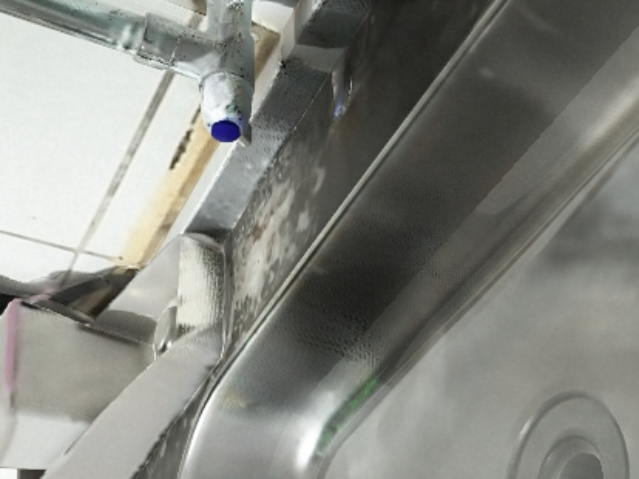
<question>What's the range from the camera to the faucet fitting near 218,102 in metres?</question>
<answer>around 0.532 m</answer>
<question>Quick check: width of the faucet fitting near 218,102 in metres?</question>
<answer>around 0.025 m</answer>
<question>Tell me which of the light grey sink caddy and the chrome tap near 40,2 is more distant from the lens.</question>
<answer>the light grey sink caddy</answer>
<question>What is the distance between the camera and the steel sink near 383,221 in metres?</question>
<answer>around 0.573 m</answer>
